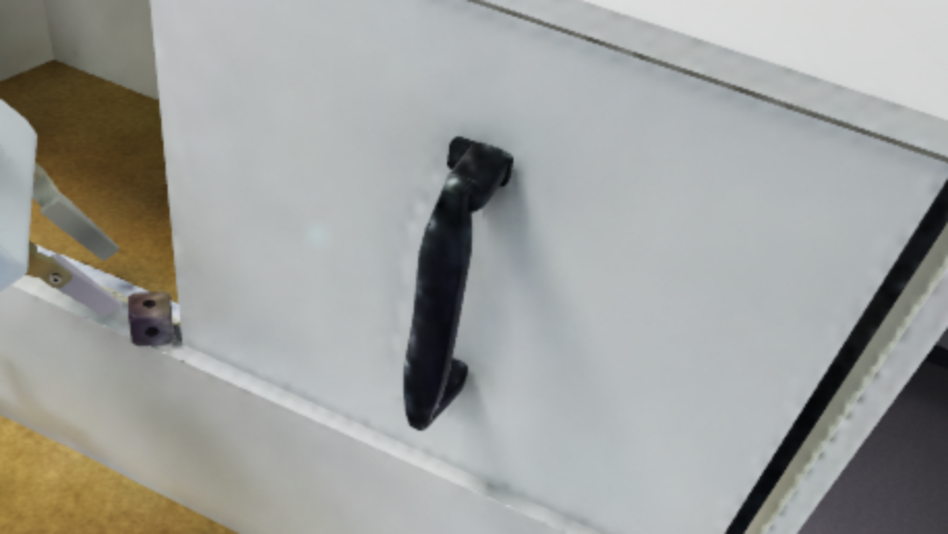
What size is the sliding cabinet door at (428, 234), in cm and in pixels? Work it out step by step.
Real size: about 49.7 cm
Opposite edges: (163, 145), (846, 374)
Apparent size = sqrt((846 - 163)^2 + (374 - 145)^2) = 720 px
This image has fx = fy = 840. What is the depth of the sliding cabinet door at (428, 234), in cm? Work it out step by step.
Depth = focal length * real size / apparent size = 840 * 49.7 / 720 = 58.0 cm
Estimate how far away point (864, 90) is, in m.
0.418
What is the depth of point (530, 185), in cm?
51.9
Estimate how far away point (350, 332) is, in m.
0.658
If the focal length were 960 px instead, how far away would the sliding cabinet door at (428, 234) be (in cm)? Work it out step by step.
Depth = focal length * real size / apparent size = 960 * 49.7 / 720 = 66.3 cm
